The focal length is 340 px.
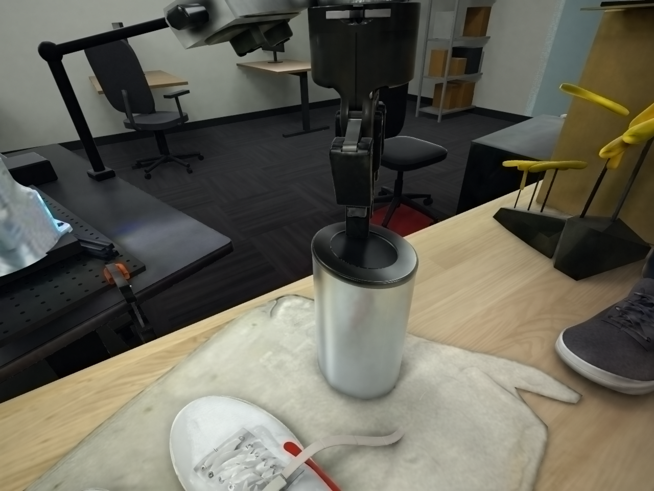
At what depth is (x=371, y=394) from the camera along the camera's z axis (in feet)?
1.105

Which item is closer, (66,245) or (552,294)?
(552,294)

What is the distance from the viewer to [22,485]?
0.290 meters

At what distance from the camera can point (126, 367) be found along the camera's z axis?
1.272ft

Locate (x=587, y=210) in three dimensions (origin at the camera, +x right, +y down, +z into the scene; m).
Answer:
(0.482, -0.064, 0.624)

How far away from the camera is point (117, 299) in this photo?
1.692ft

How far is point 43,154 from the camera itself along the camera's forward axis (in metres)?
1.114

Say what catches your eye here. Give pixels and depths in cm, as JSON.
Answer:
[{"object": "white red shoe", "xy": [310, 451], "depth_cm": 24.4}, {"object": "silver cylinder", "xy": [345, 339], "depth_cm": 29.9}, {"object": "clamp", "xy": [111, 272], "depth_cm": 50.1}, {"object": "black angular holder", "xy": [597, 234], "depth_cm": 48.1}]

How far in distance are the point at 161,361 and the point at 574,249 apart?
585 millimetres

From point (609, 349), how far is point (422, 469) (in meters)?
0.230

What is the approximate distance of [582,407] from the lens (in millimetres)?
335

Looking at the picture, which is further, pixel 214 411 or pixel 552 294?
pixel 552 294

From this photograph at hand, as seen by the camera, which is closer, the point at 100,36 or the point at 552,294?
the point at 552,294

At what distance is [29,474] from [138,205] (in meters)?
0.593

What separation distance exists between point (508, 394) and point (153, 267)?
0.551m

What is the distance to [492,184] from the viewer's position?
139.4 centimetres

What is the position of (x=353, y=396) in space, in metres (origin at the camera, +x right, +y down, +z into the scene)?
(0.027, 0.152, 0.341)

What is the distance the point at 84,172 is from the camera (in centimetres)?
96.8
